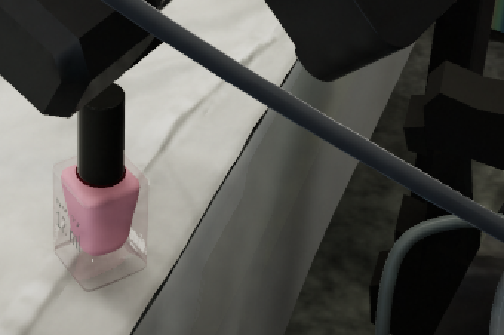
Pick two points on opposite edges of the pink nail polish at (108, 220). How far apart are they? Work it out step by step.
Physical size: about 3.6 cm
Edge pixels: (53, 222), (147, 220)
Size in pixels = sqrt((147 - 53)^2 + (222 - 220)^2) = 94 px
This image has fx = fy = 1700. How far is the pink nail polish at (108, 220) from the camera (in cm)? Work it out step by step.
Depth = focal length * physical size / size in pixels = 1700 * 3.6 / 94 = 65.1 cm
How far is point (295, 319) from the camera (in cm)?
171.4
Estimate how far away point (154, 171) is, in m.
0.676
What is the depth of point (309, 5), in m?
0.483
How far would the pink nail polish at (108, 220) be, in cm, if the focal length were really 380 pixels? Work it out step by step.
Depth = focal length * physical size / size in pixels = 380 * 3.6 / 94 = 14.6 cm
